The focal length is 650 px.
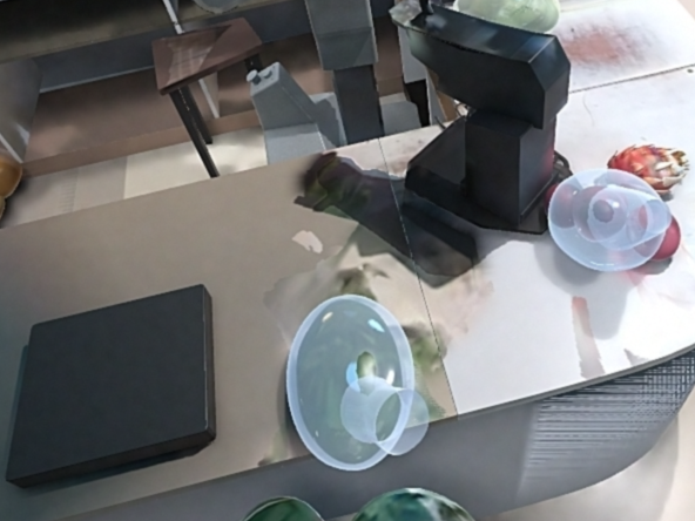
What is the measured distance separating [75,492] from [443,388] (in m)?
0.602

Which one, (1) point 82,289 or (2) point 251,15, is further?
(2) point 251,15

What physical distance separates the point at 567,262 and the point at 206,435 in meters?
0.685

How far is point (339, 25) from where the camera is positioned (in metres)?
1.609

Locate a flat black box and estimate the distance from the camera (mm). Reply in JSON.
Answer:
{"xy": [88, 405], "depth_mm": 1118}

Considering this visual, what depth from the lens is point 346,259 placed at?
1248mm

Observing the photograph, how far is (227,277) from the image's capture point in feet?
4.174

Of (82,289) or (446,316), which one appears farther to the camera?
(82,289)

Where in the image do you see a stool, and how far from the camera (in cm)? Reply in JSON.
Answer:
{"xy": [224, 46], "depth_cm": 218.0}

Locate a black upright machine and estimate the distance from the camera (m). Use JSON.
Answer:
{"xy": [494, 161], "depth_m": 1.096}

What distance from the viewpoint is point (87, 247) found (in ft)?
4.512

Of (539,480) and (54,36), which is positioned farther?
(54,36)

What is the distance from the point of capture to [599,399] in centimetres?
119.8

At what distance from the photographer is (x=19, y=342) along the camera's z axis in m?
1.270

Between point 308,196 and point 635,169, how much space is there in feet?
2.126

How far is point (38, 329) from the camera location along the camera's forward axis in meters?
1.222

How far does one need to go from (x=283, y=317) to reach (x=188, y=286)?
21.0 cm

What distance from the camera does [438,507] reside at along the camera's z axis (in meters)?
0.939

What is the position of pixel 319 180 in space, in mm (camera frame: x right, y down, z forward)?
(-57, -174, 1374)

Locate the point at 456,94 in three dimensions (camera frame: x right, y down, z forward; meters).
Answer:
(0.192, -0.293, 1.103)
